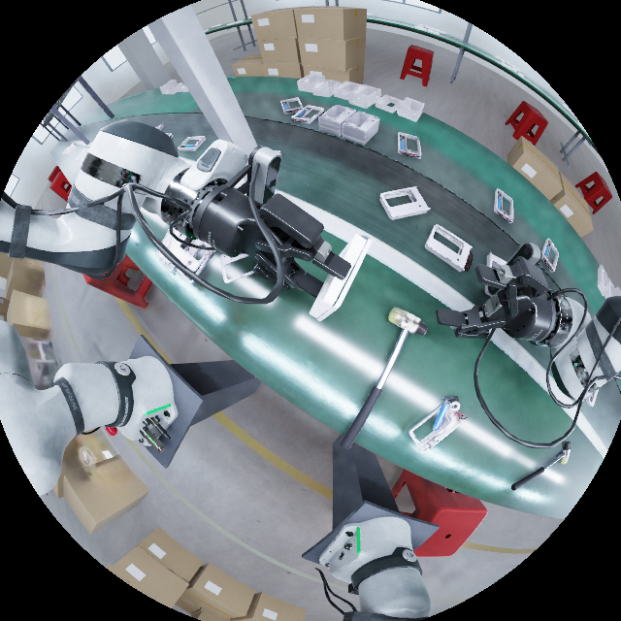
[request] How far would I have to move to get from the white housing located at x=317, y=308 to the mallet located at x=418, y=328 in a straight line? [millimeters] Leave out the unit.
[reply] 221
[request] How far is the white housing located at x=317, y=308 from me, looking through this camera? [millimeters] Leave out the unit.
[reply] 244
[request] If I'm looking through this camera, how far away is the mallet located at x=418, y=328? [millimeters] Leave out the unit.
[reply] 365
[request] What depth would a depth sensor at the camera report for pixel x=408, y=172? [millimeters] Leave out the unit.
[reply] 459
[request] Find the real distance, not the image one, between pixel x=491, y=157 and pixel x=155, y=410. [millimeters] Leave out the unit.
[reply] 1131
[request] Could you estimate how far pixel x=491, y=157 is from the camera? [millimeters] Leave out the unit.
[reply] 450
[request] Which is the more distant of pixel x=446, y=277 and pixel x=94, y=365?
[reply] pixel x=446, y=277
